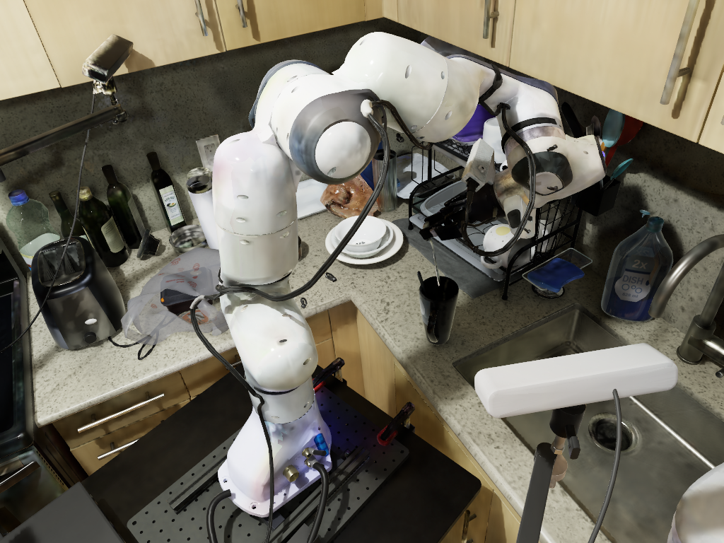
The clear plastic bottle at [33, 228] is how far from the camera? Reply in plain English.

The clear plastic bottle at [33, 228] appears at a camera distance of 147.3cm.

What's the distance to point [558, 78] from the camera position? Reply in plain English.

The camera depth at point [558, 78] is 94.5cm.

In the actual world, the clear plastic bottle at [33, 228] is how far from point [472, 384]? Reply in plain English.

The segment joining the clear plastic bottle at [33, 228] and point [472, 384] has a length of 124.5cm.

